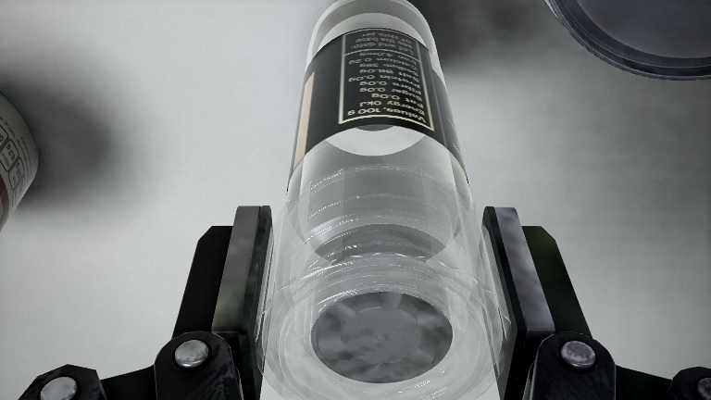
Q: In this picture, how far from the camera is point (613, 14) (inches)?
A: 5.0 in.
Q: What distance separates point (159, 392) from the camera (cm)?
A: Roughly 9.7 cm from the viewpoint.
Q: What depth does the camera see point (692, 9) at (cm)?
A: I'd estimate 12.7 cm.
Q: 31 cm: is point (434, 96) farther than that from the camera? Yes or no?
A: no
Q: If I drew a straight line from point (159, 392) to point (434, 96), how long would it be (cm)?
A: Close to 9.9 cm.
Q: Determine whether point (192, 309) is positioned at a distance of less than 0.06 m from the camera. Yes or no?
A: no
